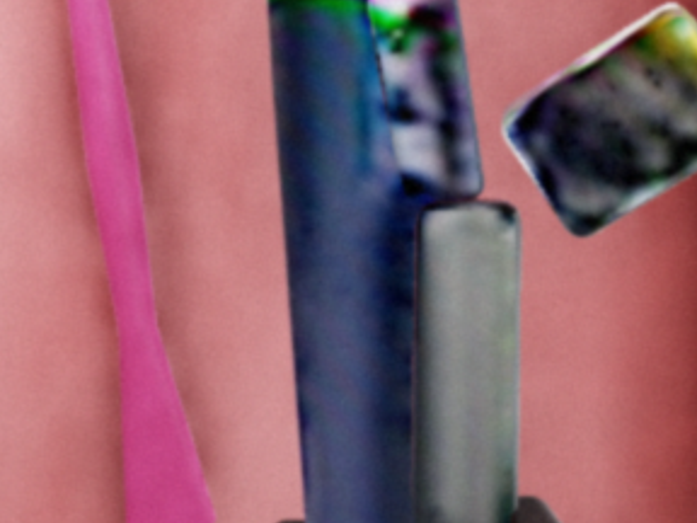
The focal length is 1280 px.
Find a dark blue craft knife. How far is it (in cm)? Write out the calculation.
Position in the image: (344, 10)
Edges: (290, 350), (519, 333)
Apparent size = √((519 - 290)² + (350 - 333)²) = 230 px
True size ≈ 1.9 cm
Distance = focal length · true size / apparent size = 1280 · 1.9 / 230 = 10.6 cm
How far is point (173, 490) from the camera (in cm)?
14.9
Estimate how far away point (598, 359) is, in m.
0.16
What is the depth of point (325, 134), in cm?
10.4
